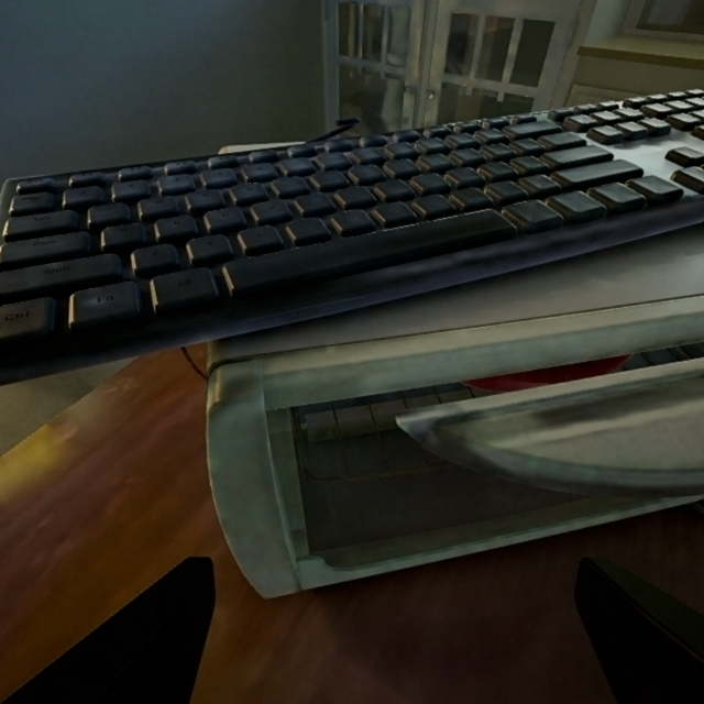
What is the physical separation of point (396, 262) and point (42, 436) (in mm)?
357

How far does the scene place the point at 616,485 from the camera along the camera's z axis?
0.127 metres

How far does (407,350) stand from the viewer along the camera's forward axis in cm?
13.7

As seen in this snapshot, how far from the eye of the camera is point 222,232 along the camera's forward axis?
162 millimetres

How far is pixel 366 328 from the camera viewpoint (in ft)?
0.475

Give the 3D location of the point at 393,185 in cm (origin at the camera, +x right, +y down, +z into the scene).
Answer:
(1.9, -7.6, 18.9)

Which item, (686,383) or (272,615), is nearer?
(686,383)

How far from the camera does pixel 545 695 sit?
0.232 metres

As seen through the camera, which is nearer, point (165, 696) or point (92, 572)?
point (165, 696)

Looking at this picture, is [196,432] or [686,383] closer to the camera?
[686,383]

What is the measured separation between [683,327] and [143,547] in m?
0.332

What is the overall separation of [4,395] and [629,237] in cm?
173.3

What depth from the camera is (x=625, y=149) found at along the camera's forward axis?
0.235 meters

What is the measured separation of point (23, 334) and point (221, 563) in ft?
0.719

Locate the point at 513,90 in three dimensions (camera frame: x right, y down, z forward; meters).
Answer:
(0.580, -0.941, 1.491)

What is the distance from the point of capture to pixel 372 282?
14.7 cm

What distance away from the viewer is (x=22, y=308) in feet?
0.410
